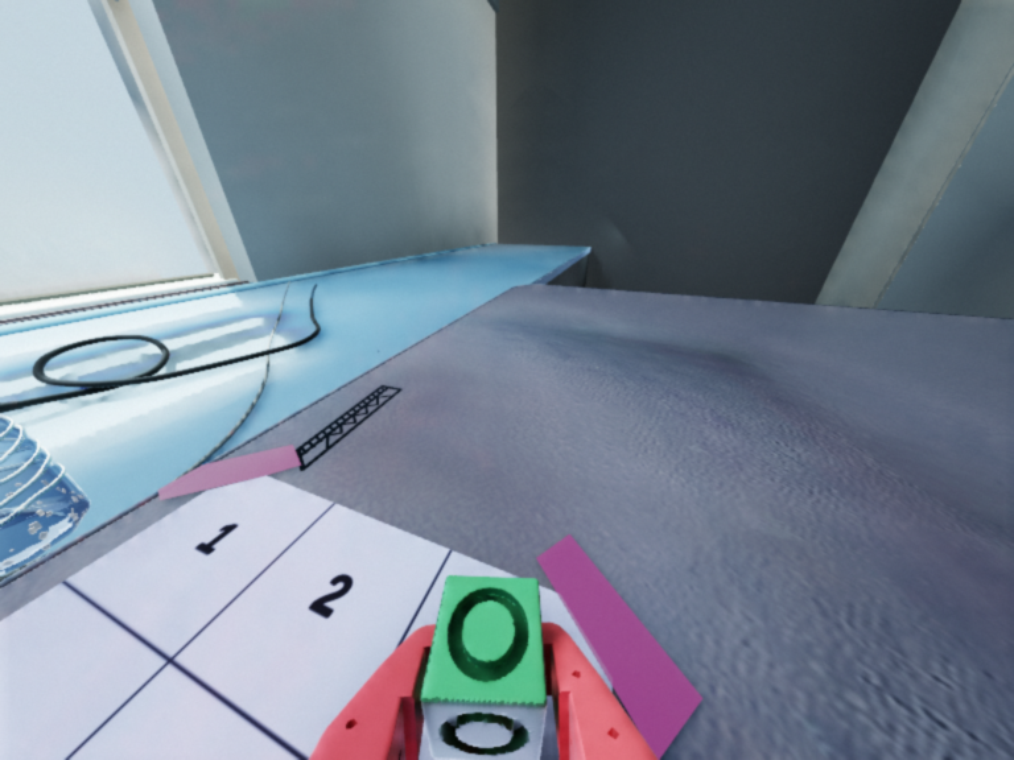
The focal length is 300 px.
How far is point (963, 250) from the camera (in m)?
1.009
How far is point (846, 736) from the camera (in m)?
0.074
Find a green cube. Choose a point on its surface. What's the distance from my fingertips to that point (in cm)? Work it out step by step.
Where the fingertips would meet: at (480, 632), depth ≈ 7.1 cm
Green cube: at (470, 693), depth ≈ 5.2 cm
Forward = object depth − fingertip depth = 5.2 − 7.1 = -1.9 cm
Right of the fingertips ≈ 0.0 cm
Down from the fingertips ≈ -0.6 cm
Straight-line distance = √(forward² + right² + down²) = √((-1.9)² + 0.0² + (-0.6)²) = 2.0 cm
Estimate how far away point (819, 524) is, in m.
0.126
